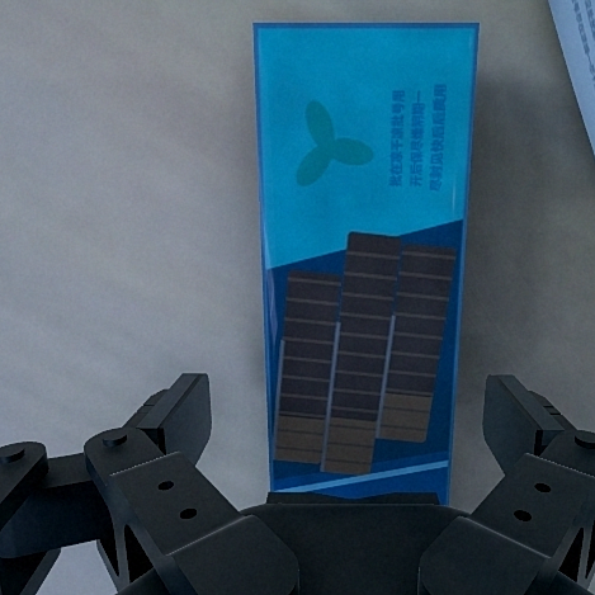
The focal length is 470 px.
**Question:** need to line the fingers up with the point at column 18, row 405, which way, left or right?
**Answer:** left

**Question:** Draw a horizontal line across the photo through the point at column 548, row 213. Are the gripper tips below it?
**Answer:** yes

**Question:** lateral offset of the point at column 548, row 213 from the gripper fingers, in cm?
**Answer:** right 6.9

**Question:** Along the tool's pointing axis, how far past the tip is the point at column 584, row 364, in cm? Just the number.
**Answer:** 2.3

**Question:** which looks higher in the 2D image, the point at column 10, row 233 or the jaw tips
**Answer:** the point at column 10, row 233

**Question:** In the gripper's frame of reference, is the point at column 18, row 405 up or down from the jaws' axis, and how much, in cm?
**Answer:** down 1.5

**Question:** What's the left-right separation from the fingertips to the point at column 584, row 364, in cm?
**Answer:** right 8.8

